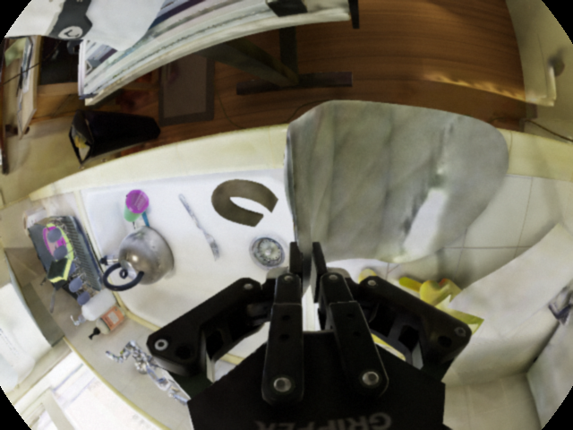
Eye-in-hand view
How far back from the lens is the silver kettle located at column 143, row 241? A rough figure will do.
Roughly 61 cm.
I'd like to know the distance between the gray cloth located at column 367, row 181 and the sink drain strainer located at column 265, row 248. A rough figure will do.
Roughly 42 cm.
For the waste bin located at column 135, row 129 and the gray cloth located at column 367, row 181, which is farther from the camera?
The waste bin.
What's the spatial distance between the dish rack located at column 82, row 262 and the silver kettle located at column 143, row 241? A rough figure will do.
Roughly 34 cm.
